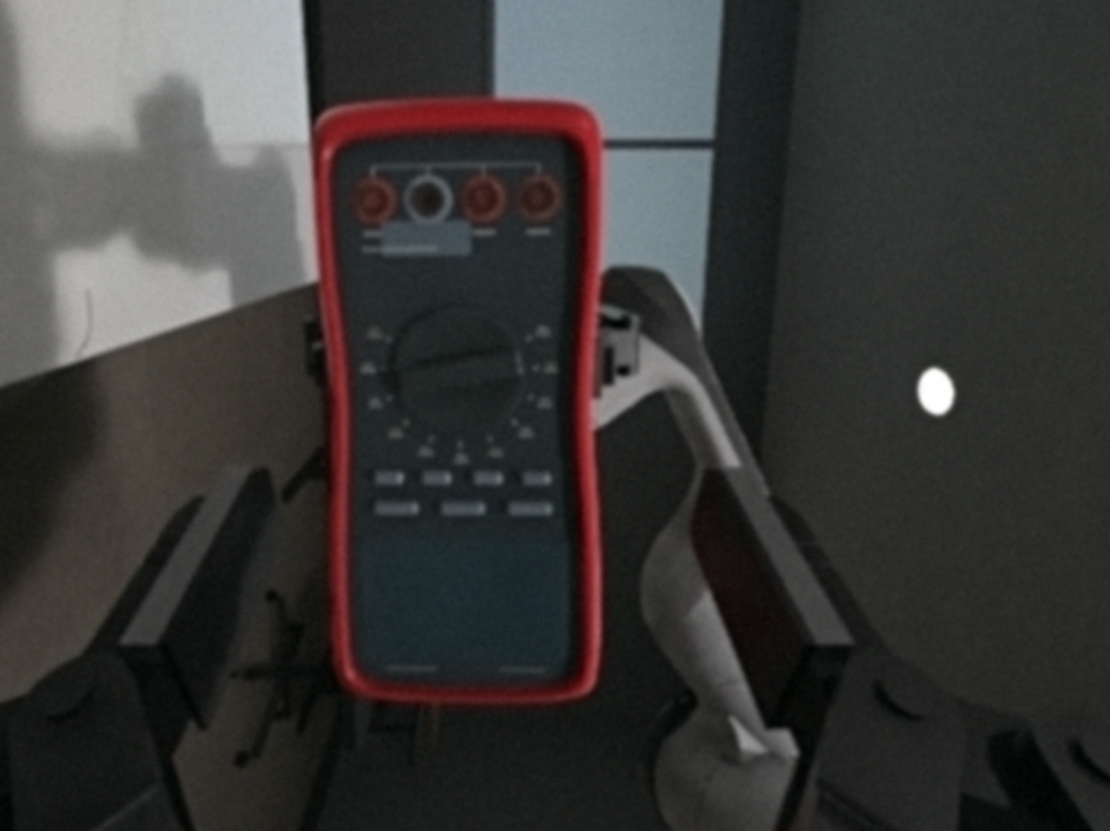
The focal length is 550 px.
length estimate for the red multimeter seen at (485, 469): 0.19 metres.
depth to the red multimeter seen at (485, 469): 0.17 metres.
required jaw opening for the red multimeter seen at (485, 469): 0.08 metres.
